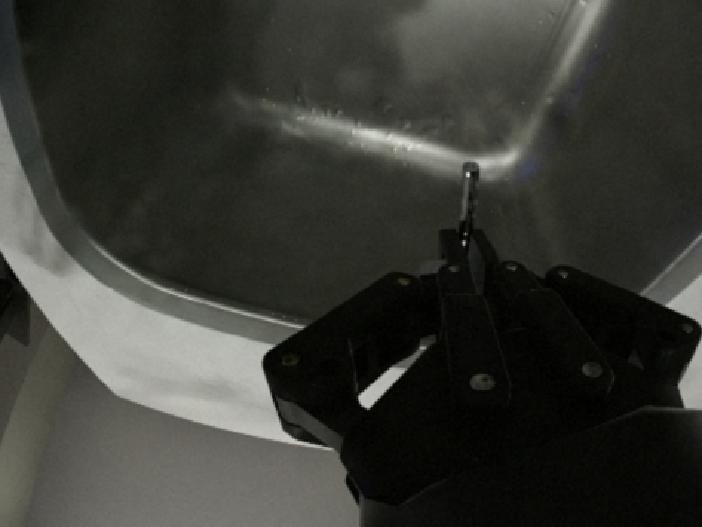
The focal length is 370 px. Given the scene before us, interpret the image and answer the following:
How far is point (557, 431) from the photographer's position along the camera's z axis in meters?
0.06

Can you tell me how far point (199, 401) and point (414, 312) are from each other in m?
0.39

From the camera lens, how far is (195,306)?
258 mm

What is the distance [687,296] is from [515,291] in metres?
0.19

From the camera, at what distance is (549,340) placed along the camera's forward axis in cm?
7.9

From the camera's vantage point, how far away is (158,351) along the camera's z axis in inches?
11.97

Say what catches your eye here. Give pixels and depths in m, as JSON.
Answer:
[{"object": "metal rod", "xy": [471, 208], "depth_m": 0.141}]

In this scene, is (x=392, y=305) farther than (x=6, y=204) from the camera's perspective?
No

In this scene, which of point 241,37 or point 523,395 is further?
point 241,37

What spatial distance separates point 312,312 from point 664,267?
0.26 meters

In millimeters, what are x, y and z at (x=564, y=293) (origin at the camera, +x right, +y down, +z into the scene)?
(69, 10, 108)

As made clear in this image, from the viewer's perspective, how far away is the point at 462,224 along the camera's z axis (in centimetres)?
15.0

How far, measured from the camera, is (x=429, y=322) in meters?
0.12

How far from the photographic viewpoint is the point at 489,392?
6.8 cm

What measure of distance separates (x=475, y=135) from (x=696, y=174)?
238 millimetres

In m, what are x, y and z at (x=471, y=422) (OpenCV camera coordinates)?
(0.024, 0.033, 0.069)

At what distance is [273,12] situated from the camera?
28.9cm

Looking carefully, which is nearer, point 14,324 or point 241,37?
point 241,37
